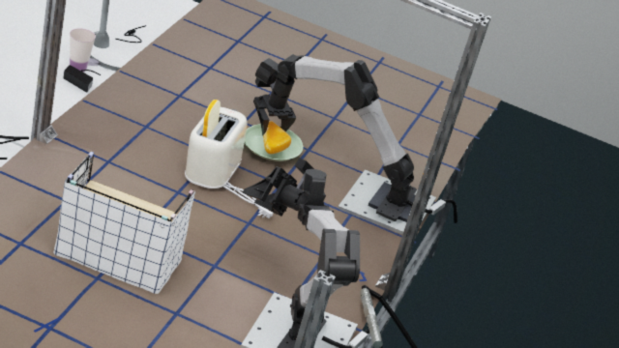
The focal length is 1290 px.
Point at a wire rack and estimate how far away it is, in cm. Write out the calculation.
Location: (145, 230)
Edge pixels: (61, 199), (183, 245)
Size in pixels = √((183 − 61)² + (245 − 199)²) = 130 px
Physical size ≈ 35.4 cm
Distance = focal length × physical size ÷ size in pixels = 1290 × 35.4 ÷ 130 = 351.3 cm
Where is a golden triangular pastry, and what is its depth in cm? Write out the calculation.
Location: (274, 137)
Edge pixels: (265, 132), (284, 149)
Size in pixels = √((284 − 265)² + (149 − 132)²) = 25 px
Physical size ≈ 8.3 cm
Distance = focal length × physical size ÷ size in pixels = 1290 × 8.3 ÷ 25 = 428.3 cm
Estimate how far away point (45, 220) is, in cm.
359.9
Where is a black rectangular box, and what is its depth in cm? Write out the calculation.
Location: (81, 77)
Edge pixels: (63, 69), (91, 86)
Size in pixels = √((91 − 63)² + (86 − 69)²) = 33 px
Physical size ≈ 11.1 cm
Distance = focal length × physical size ÷ size in pixels = 1290 × 11.1 ÷ 33 = 433.9 cm
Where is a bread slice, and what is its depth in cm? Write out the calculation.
Location: (213, 108)
Edge pixels: (209, 135), (214, 99)
Size in pixels = √((214 − 209)² + (135 − 99)²) = 36 px
Physical size ≈ 10.7 cm
Distance = focal length × physical size ÷ size in pixels = 1290 × 10.7 ÷ 36 = 383.4 cm
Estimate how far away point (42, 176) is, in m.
3.76
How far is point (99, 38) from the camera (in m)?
4.55
